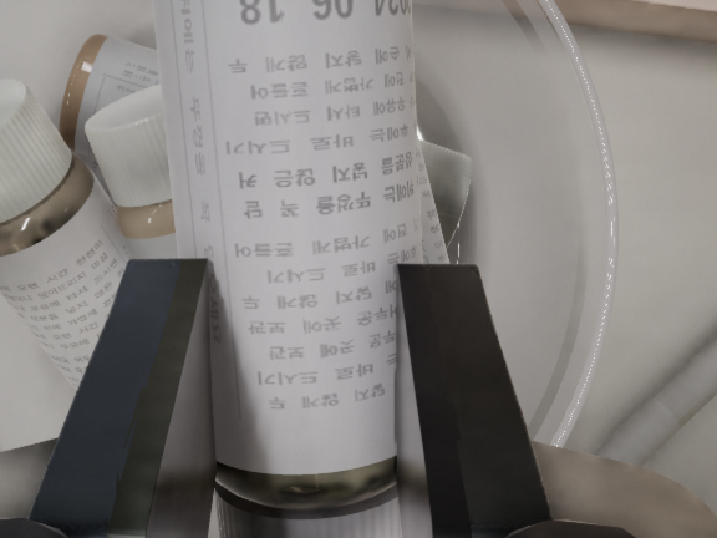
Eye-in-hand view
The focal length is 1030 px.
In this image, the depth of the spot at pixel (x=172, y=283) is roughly 8.7 cm.
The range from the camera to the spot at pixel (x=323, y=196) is 8.8 cm.
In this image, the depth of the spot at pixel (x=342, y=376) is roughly 9.2 cm.
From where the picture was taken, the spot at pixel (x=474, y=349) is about 8.0 cm away.
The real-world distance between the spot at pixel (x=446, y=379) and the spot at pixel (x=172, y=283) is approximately 2.6 cm.
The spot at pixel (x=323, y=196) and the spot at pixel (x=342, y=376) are 1.7 cm apart.
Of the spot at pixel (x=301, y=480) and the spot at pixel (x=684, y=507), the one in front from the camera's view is the spot at pixel (x=684, y=507).
